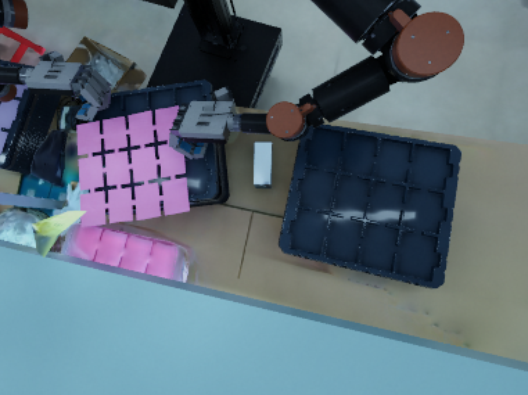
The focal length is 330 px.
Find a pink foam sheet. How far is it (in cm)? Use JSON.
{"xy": [178, 198], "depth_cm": 91.3}
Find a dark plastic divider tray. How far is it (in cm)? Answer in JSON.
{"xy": [151, 94], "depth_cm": 99.0}
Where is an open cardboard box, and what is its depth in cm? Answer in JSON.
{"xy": [83, 50], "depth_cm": 156.0}
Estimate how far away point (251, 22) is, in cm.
157.0
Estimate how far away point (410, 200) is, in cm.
80.5
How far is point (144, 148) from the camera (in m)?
0.952
